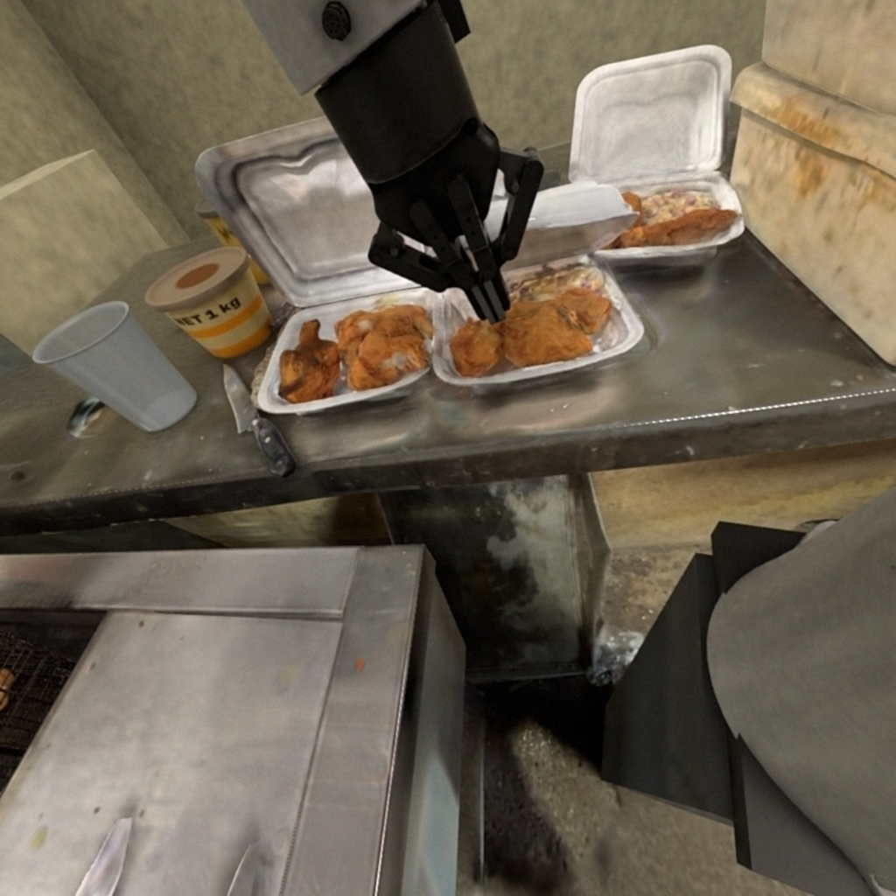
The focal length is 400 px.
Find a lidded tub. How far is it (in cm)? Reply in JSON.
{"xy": [220, 332], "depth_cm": 53.9}
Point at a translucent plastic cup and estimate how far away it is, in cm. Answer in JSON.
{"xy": [150, 395], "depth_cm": 47.0}
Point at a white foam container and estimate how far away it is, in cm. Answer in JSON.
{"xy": [628, 130], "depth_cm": 60.1}
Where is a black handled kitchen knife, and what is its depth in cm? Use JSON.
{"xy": [276, 458], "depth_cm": 40.1}
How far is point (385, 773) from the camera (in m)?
0.242
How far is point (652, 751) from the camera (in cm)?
35.3
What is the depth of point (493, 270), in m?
0.280
